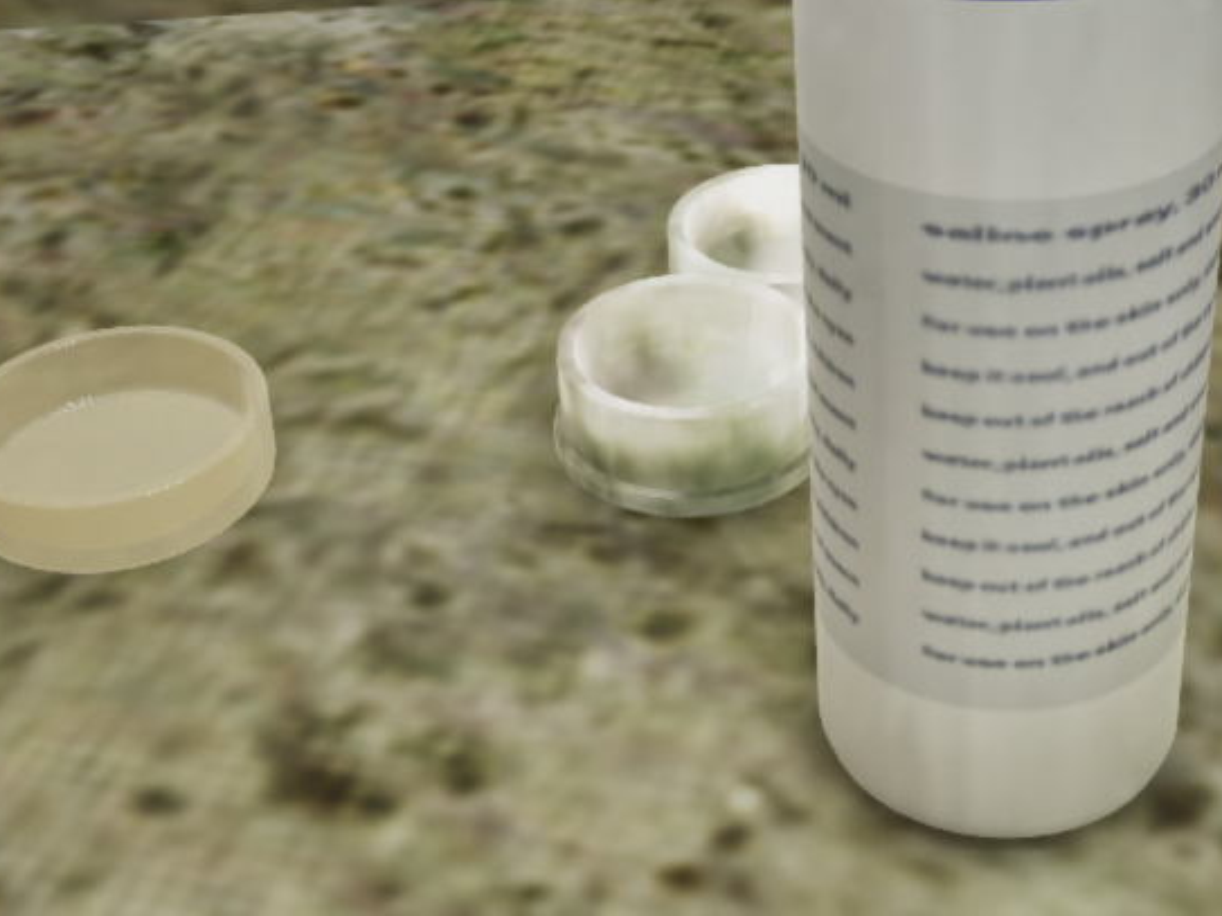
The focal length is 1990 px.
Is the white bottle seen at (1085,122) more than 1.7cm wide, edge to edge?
yes
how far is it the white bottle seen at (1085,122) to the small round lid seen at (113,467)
13.4cm
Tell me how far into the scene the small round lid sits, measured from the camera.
23.3cm
